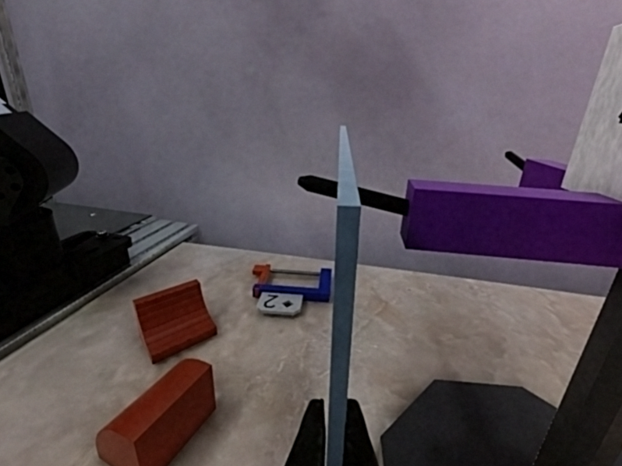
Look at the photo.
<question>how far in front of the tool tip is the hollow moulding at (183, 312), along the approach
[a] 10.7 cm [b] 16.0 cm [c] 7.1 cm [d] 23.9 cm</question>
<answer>[b]</answer>
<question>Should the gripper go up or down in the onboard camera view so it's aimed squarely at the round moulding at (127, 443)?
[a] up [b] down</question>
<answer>[b]</answer>
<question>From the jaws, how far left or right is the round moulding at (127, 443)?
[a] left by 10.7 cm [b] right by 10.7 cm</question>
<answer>[a]</answer>
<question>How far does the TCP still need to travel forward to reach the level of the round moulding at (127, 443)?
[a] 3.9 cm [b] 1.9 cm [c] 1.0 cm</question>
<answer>[a]</answer>
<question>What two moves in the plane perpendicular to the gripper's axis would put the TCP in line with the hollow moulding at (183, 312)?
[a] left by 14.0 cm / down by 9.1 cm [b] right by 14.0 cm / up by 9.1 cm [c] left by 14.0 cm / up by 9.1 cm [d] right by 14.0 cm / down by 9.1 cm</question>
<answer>[a]</answer>
